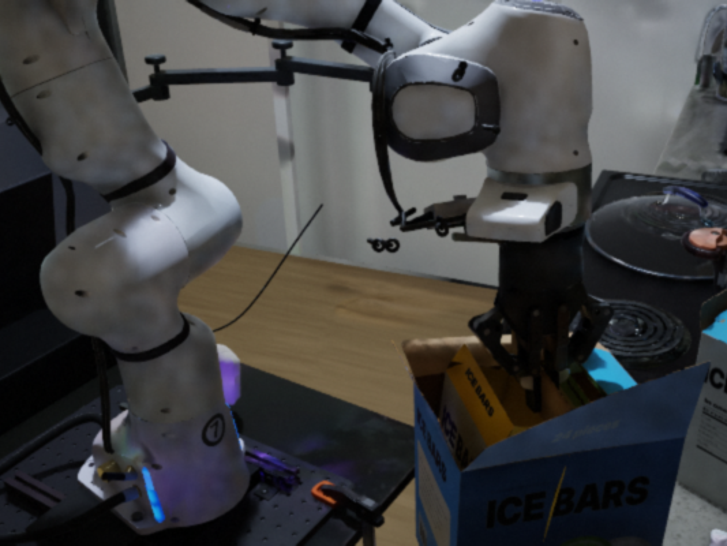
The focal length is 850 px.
greater camera distance (the spot at pixel 467,496, the spot at pixel 108,318):
the spot at pixel 108,318
greater camera distance (the spot at pixel 675,34, the spot at pixel 303,425):
the spot at pixel 675,34
greater camera distance (the spot at pixel 10,407, the spot at pixel 154,381):
the spot at pixel 10,407
the spot at pixel 157,175 camera range:
89cm
real distance the spot at pixel 675,34 to the spot at pixel 303,425:
177cm
distance the spot at pixel 154,381 to the spot at pixel 157,175:
23cm
